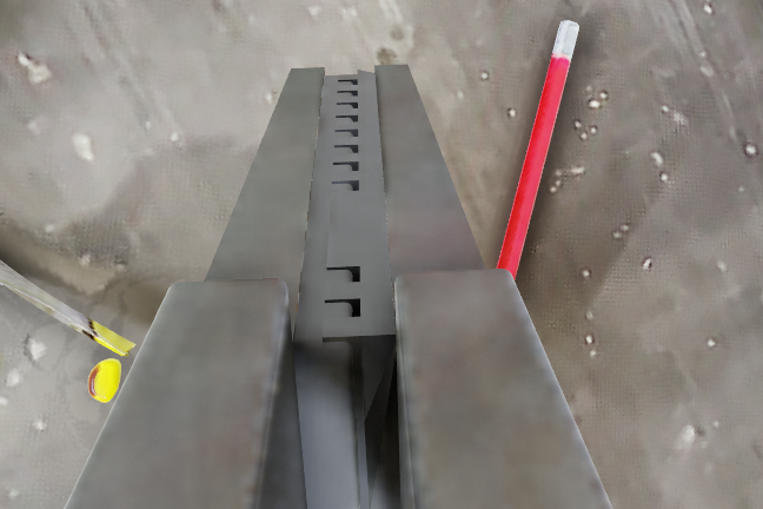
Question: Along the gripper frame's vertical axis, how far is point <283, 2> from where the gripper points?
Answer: down 2.6 centimeters

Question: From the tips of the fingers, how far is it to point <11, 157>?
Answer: ~20.8 centimeters

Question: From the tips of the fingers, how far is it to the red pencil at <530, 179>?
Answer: ~21.4 centimeters

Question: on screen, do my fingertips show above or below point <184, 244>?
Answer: above

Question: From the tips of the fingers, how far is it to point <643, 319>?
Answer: ~24.3 centimeters

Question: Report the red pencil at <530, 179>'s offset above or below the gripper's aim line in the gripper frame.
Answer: down 8.2 centimeters

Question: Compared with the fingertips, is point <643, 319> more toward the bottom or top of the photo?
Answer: bottom

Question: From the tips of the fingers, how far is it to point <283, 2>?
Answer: ~21.3 centimeters

